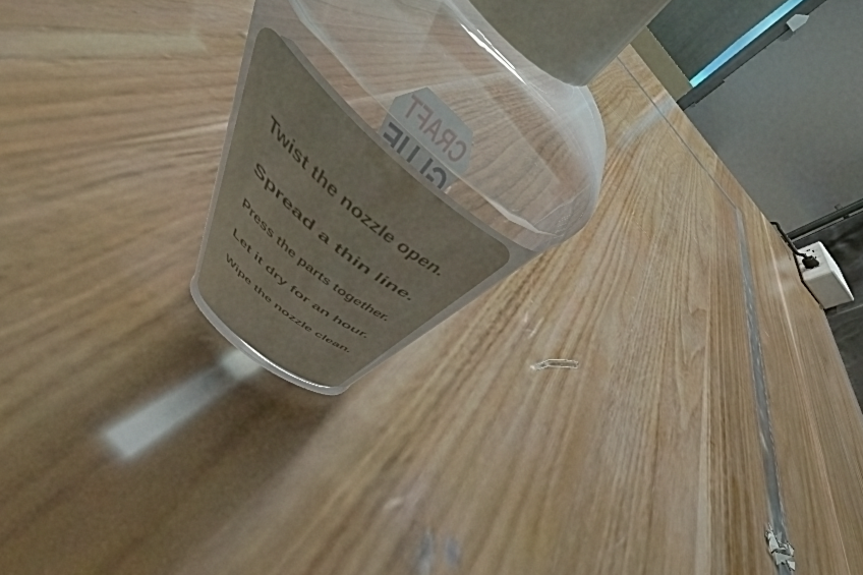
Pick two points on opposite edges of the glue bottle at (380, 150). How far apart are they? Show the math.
Physical size: about 5.7 cm
Edges: (229, 118), (598, 196)
Size in the image = sqrt((598 - 229)^2 + (196 - 118)^2) = 377 px
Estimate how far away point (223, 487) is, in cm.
9.5
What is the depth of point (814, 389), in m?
0.45
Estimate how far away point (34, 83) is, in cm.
11.0
